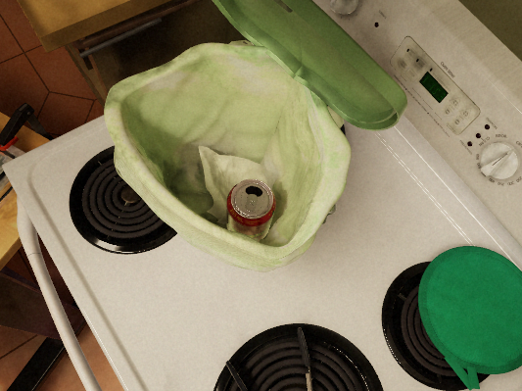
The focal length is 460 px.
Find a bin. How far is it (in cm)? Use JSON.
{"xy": [376, 109], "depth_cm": 47.2}
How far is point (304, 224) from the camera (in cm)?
51.2
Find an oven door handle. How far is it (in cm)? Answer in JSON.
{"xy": [25, 229], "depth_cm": 74.8}
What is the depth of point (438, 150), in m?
0.67
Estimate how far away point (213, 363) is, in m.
0.64
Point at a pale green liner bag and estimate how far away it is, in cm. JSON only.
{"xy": [287, 129], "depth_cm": 61.9}
